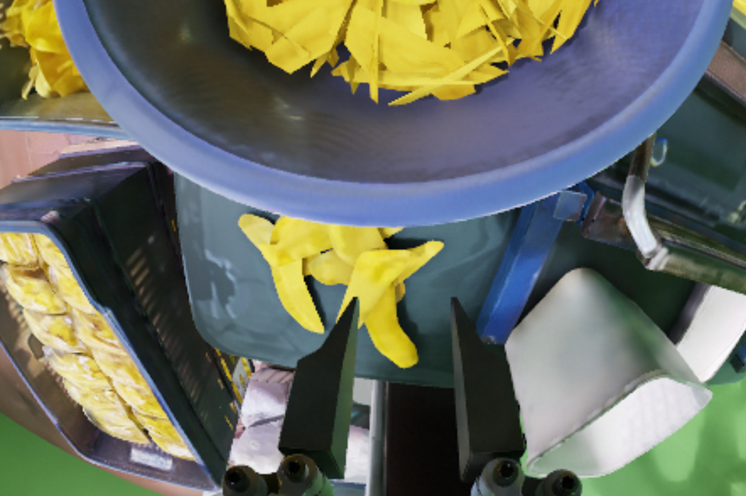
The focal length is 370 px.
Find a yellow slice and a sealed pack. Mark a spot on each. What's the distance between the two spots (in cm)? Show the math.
Yellow slice: at (373, 284), depth ~ 28.1 cm
Sealed pack: at (115, 410), depth ~ 51.8 cm
Difference across the image ~ 62.1 cm
Depth difference = 51.8 - 28.1 = 23.7 cm
Distance = sqrt(difference across the image**2 + depth difference**2) = sqrt(62.1**2 + 23.7**2) = 66.5 cm
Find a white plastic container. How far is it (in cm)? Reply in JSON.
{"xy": [632, 383], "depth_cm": 19.2}
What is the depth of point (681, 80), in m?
0.10
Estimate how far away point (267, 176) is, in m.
0.11
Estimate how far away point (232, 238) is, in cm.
28.9
